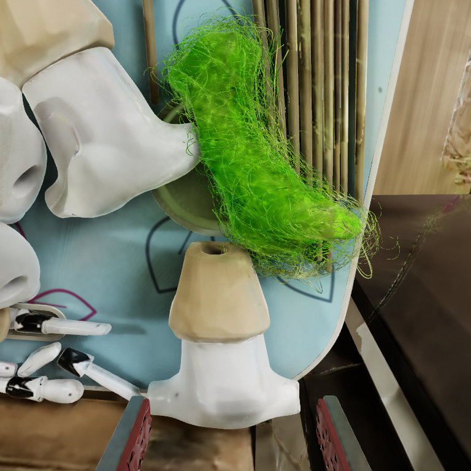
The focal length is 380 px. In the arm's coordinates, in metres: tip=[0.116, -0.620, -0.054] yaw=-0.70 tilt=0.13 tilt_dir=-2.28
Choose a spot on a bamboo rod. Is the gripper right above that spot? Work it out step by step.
Bamboo rod: pixel (326, 134)
Going straight down, the gripper lands at: (234, 371)
Error right in the image ≈ 0.043 m
Error up in the image ≈ 0.109 m
Image right, in the arm's axes = (cos(yaw), sin(yaw)) = (cos(-0.70), sin(-0.70)) = (0.765, -0.644)
Image up, in the arm's axes = (-sin(yaw), cos(yaw)) = (0.644, 0.765)
Move = error right × image right + error up × image up = 0.043 × (0.765, -0.644) + 0.109 × (0.644, 0.765) = (0.103, 0.056) m
Target = tip + move = (0.116, -0.620) + (0.103, 0.056) = (0.219, -0.564) m
Distance to move = √(0.103² + 0.056²) = 0.117 m
Lined up (within 0.02 m)? 0.117 ≥ 0.02, so no
